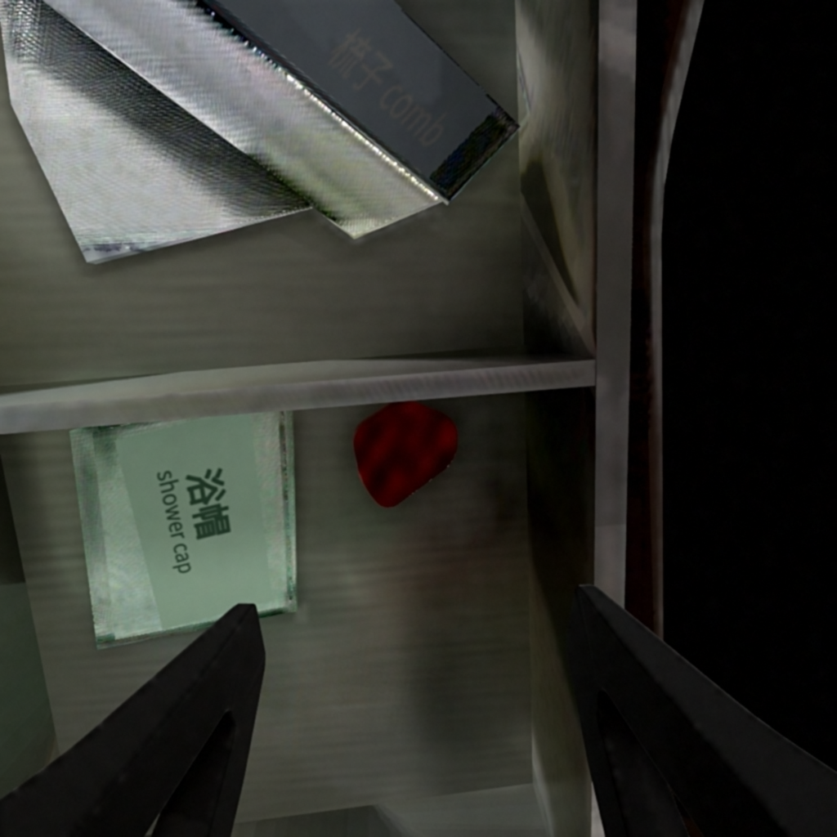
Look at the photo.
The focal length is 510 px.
For the long dark slim box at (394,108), give the up-or-down offset from the gripper's boresight in the wrist image.
A) up by 8.4 cm B) down by 8.4 cm
A
For the point at (332,82), give the up-or-down offset from the gripper's boresight in the wrist image.
A) down by 9.1 cm B) up by 9.1 cm
B
For the point at (190,104), give the up-or-down offset from the gripper's boresight in the wrist image.
A) up by 8.6 cm B) down by 8.6 cm
A
Say whether the small red block at (386,454) is less than 6.6 cm from the pincer tips.
A) No B) Yes
A
The point at (190,104), left of the hand or right of it?
A) left B) right
A
How far does the long dark slim box sit to either side of the jaws?
left by 0.7 cm
